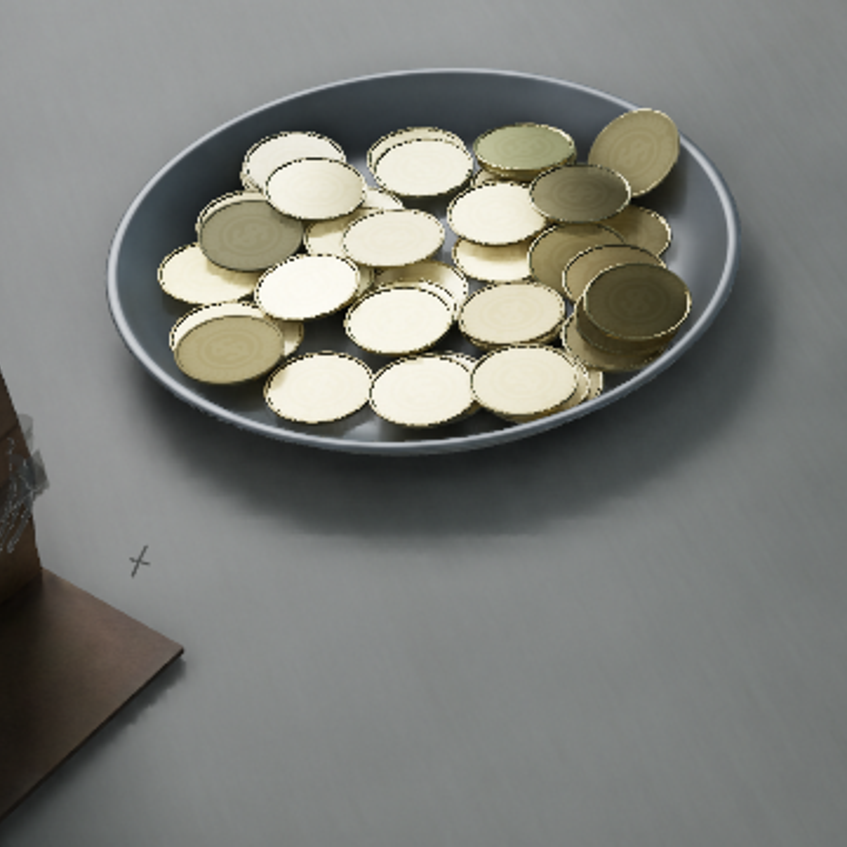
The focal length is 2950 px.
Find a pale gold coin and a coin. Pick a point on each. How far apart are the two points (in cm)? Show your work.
Pale gold coin: at (318, 236), depth ≈ 96.0 cm
Coin: at (645, 295), depth ≈ 92.4 cm
Offset across the image ≈ 10.9 cm
Depth offset = 96.0 - 92.4 = 3.6 cm
Straight-line distance = √(offset across the image² + depth offset²) = √(10.9² + 3.6²) = 11.5 cm
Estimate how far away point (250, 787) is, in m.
0.787
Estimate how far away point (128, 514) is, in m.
0.871
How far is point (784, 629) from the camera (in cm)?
82.9
